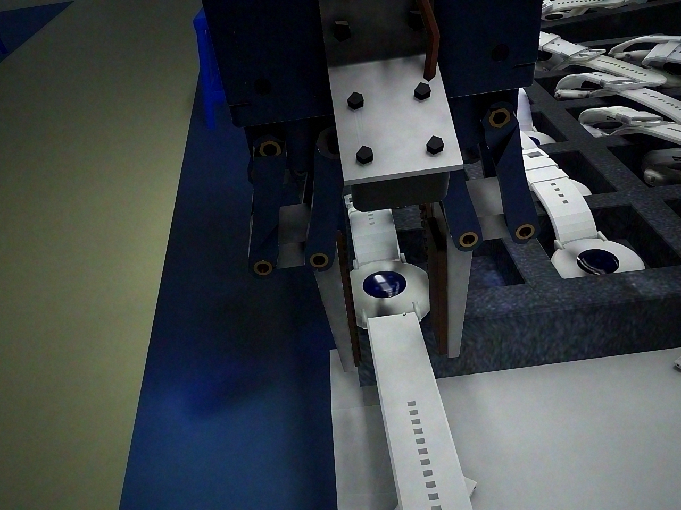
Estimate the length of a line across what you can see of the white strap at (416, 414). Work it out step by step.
Physical size ≈ 2.1 cm
Opposite edges: (383, 420), (444, 409)
Size in the image = √((444 − 383)² + (420 − 409)²) = 62 px
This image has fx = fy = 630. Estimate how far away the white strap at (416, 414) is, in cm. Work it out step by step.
Depth = focal length × physical size ÷ size in the image = 630 × 2.1 ÷ 62 = 21.3 cm
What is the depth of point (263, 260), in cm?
20.0
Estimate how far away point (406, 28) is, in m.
0.15
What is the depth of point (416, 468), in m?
0.20
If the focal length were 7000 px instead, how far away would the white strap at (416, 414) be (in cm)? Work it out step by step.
Depth = focal length × physical size ÷ size in the image = 7000 × 2.1 ÷ 62 = 237.1 cm
